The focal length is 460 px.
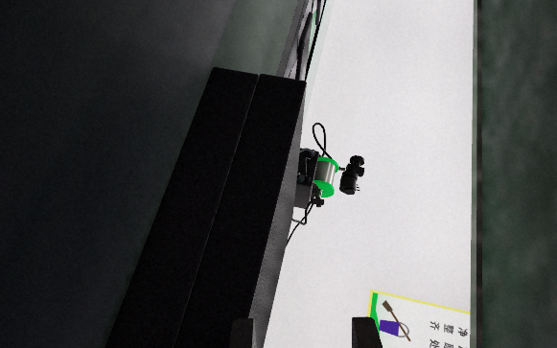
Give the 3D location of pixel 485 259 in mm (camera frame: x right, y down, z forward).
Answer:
(391, 161, 891)

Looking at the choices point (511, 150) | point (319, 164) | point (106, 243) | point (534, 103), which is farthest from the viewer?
point (319, 164)

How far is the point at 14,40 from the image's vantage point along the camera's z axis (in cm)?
12.4

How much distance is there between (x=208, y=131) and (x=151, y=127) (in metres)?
0.086

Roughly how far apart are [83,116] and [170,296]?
0.127 meters

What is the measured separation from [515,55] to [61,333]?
100.5 cm

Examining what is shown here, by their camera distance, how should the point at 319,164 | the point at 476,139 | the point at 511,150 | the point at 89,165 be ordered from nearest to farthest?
the point at 89,165
the point at 511,150
the point at 476,139
the point at 319,164

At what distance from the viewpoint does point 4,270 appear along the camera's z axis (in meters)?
0.136

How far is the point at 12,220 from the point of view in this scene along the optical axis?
13.6 centimetres

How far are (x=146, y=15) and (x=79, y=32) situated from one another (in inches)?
2.01

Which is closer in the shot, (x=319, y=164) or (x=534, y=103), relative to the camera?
(x=534, y=103)

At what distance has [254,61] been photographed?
495 mm

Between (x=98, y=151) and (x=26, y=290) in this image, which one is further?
(x=98, y=151)

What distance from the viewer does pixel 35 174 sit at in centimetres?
14.3

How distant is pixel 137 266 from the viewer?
261 mm

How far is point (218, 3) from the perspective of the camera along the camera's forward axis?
29.1 centimetres

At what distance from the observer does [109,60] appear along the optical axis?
175 millimetres

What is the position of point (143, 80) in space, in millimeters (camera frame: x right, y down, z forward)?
(-61, -43, 206)

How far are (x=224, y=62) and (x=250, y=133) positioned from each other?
9.2 cm

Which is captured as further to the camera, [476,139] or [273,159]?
[476,139]

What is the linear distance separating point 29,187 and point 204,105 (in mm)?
187

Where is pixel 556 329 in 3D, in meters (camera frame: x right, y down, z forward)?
(0.357, 0.200, 0.610)

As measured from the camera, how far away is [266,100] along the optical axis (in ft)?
1.065
